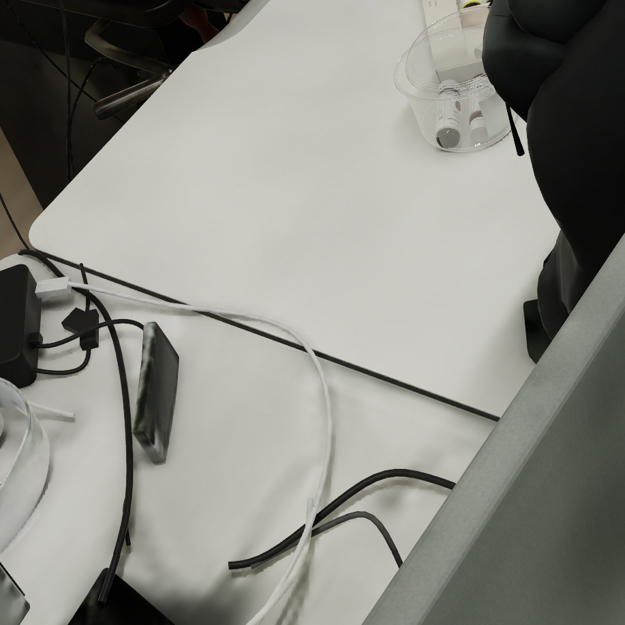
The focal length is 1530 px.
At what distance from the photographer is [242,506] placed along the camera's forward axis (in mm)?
1252

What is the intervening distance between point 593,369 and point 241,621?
0.507m

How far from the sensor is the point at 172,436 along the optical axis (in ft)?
4.338

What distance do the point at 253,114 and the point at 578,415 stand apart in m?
0.890

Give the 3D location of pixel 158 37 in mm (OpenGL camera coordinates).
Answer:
(-219, 391, -2173)

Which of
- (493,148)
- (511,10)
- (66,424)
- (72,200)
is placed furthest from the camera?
(72,200)

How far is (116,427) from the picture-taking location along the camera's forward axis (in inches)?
52.97

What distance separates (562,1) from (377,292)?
0.470m

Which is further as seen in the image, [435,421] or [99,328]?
[99,328]

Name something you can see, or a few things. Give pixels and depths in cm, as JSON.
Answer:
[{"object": "hub", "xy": [155, 345], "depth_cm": 133.1}]

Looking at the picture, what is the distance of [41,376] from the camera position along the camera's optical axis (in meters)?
1.411

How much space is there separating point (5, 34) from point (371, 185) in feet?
3.209

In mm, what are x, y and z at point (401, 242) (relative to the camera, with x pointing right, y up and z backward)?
(82, 65, -1410)

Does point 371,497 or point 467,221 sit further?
point 467,221

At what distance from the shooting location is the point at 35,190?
254.9 centimetres

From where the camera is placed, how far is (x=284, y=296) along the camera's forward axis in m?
1.402

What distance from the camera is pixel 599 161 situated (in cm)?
96.9

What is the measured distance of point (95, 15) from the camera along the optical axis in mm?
1788
